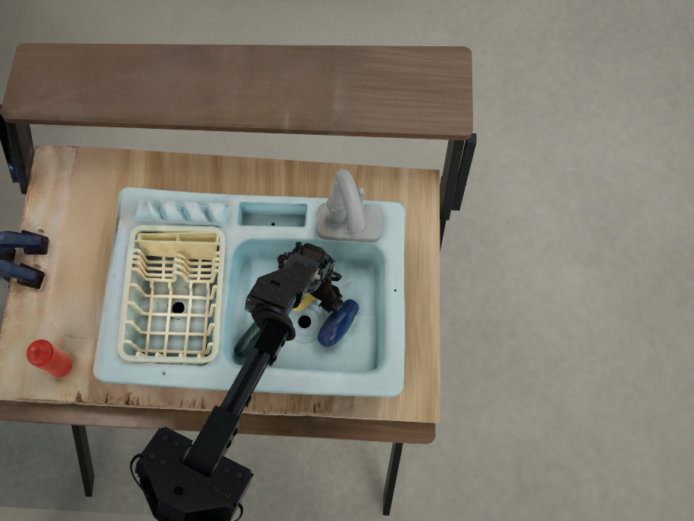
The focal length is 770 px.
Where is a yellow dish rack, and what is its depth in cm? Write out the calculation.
Location: (200, 240)
Edge pixels: (167, 362), (175, 225)
Size in pixels = sqrt((175 - 167)**2 + (362 - 225)**2) = 137 px
Actual size ~ 18.4 cm
Distance from the camera = focal length * actual size / size in pixels = 770 * 18.4 / 137 = 103.4 cm
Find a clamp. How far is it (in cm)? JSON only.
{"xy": [32, 242], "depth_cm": 109.4}
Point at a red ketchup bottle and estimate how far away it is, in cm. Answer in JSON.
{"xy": [64, 363], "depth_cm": 102.5}
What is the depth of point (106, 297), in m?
1.00
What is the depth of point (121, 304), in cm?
100.2
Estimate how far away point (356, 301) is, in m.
1.07
